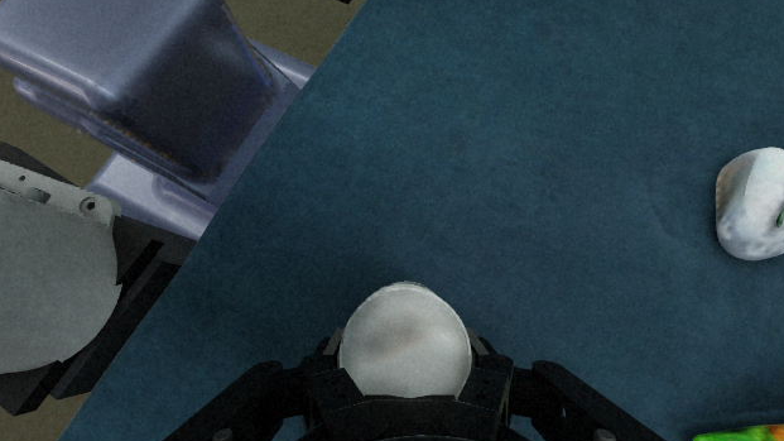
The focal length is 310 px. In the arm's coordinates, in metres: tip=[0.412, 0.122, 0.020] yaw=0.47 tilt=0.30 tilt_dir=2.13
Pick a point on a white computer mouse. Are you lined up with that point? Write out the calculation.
White computer mouse: pixel (759, 181)
Spot straight below the gripper: (403, 333)
Gap right in the image ≈ 0.303 m
Gap up in the image ≈ 0.128 m
Image right, in the arm's axes = (cos(yaw), sin(yaw)) = (cos(0.47), sin(0.47)) = (0.892, 0.453)
Image up, in the arm's axes = (-sin(yaw), cos(yaw)) = (-0.453, 0.892)
Move = gap right * image right + gap up * image up = 0.303 * (0.892, 0.453) + 0.128 * (-0.453, 0.892) = (0.212, 0.251) m
New position = tip + move = (0.412, 0.122) + (0.212, 0.251) = (0.624, 0.373) m
Distance to move = sqrt(0.212^2 + 0.251^2) = 0.329 m
Lined up (within 0.02 m)? 0.329 >= 0.02, so no
